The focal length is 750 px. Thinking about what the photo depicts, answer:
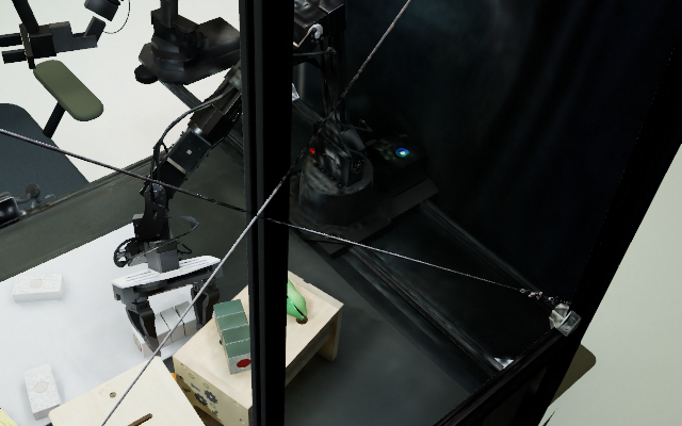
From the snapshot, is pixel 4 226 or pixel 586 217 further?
pixel 4 226

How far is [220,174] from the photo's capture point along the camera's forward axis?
4.601 ft

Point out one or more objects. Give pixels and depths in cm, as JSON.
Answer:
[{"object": "bright green oblong toy", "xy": [301, 299], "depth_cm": 101.3}, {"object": "white speckled block", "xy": [39, 378], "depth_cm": 104.4}, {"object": "green sushi slice", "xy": [234, 337], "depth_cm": 95.2}]

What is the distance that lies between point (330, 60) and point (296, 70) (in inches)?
18.40

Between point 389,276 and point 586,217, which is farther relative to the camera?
point 389,276

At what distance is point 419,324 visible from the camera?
3.908 feet

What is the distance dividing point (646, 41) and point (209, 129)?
1.820 feet

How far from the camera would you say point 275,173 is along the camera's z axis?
0.440 m

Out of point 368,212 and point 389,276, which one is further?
point 368,212

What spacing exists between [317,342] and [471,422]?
0.253m

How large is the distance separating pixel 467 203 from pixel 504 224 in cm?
9.2

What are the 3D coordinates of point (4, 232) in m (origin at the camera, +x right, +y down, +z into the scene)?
(-0.566, 0.033, 1.265)

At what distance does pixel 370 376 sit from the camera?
111.6cm

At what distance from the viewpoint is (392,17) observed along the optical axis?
1295mm

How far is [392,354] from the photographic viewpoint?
114.6 centimetres

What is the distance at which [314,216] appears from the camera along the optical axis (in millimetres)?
1293

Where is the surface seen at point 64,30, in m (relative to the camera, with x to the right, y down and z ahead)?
(-0.490, -0.324, 1.331)

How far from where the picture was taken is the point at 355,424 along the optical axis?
1.059 m
